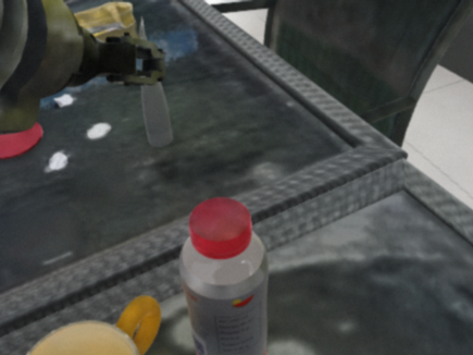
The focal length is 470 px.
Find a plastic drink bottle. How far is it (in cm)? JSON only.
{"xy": [222, 304], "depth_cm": 30.1}
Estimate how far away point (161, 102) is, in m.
0.593
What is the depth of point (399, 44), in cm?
79.5
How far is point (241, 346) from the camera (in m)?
0.345
